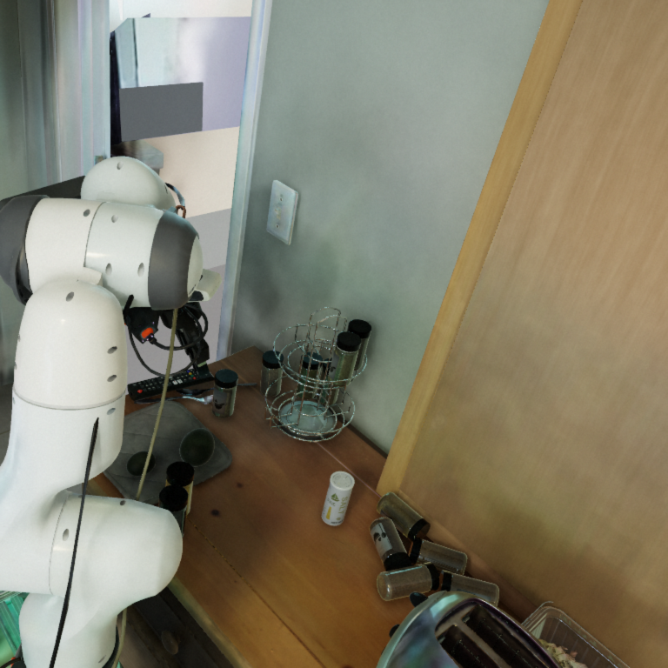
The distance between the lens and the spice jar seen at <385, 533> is 119 centimeters.
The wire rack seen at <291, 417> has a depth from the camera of 144 centimeters.
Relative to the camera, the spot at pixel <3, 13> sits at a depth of 200 centimeters.
